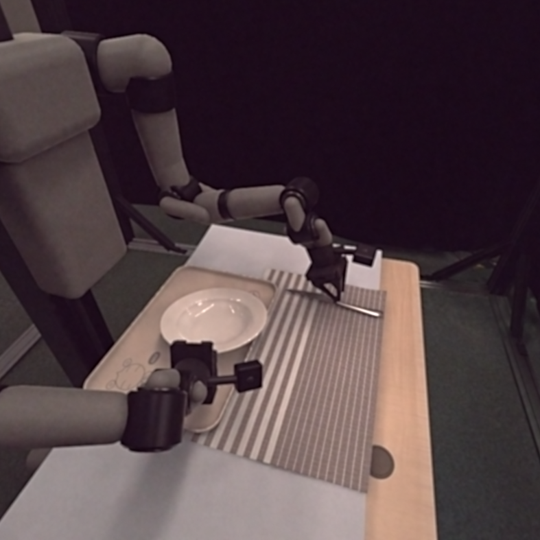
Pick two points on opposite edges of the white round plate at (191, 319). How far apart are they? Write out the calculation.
Real span: about 20.7 cm
Opposite edges: (160, 320), (266, 320)
Span in the image = 266 - 160 = 106 px
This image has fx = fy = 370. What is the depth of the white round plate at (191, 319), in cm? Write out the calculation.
Depth = focal length * real span / span in the image = 370 * 20.7 / 106 = 72.3 cm
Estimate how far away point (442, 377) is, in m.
1.45
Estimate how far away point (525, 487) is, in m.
1.15
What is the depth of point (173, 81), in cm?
66.2
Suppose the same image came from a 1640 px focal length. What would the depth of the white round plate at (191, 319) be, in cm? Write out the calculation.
Depth = focal length * real span / span in the image = 1640 * 20.7 / 106 = 320.3 cm
